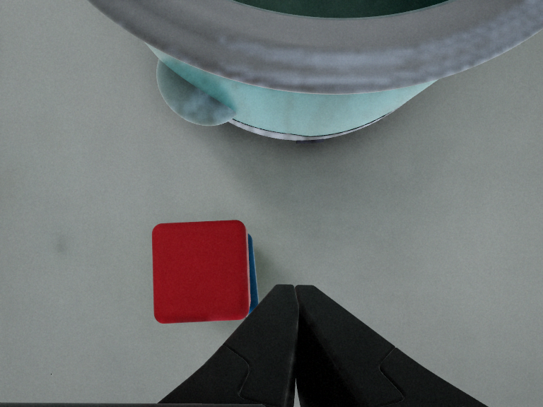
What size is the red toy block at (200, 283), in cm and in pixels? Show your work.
True span ≈ 2.6 cm
Edges: (198, 221), (202, 322)
Span in pixels = sqrt((202 - 198)^2 + (322 - 221)^2) = 101 px
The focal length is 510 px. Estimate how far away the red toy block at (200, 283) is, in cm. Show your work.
Distance = focal length * true span / span in pixels = 510 * 2.6 / 101 = 13.1 cm
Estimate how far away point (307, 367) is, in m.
0.090
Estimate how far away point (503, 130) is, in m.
0.220
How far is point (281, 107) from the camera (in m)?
0.138
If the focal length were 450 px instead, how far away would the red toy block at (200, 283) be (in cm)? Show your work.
Distance = focal length * true span / span in pixels = 450 * 2.6 / 101 = 11.6 cm
